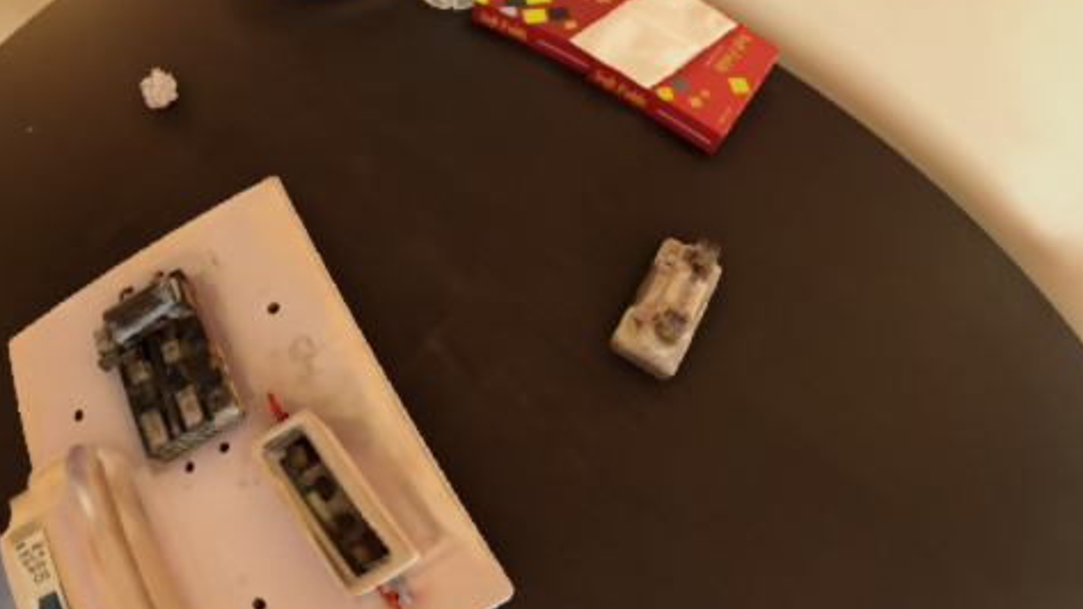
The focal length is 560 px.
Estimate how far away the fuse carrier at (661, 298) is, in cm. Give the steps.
Real size ~ 3.7 cm
Edge pixels: (638, 287), (700, 318)
Size in the image = sqrt((700 - 638)**2 + (318 - 287)**2) = 69 px
Depth = focal length * real size / size in the image = 560 * 3.7 / 69 = 30.0 cm
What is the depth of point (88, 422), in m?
0.232
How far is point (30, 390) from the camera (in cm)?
23.7
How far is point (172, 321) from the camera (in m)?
0.235
